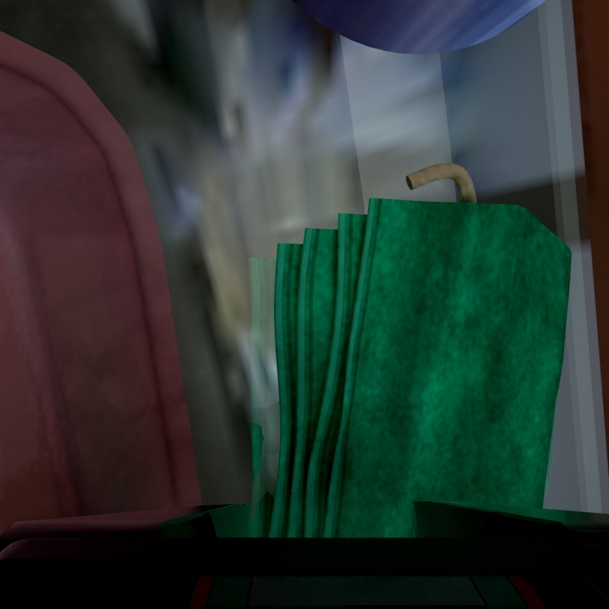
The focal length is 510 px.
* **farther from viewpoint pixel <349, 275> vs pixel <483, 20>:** pixel <349, 275>
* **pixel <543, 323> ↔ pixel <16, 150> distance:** 16 cm
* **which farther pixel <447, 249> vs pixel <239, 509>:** pixel <447, 249>
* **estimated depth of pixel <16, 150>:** 12 cm
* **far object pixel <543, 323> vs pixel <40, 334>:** pixel <543, 323>
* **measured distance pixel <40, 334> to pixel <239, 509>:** 6 cm
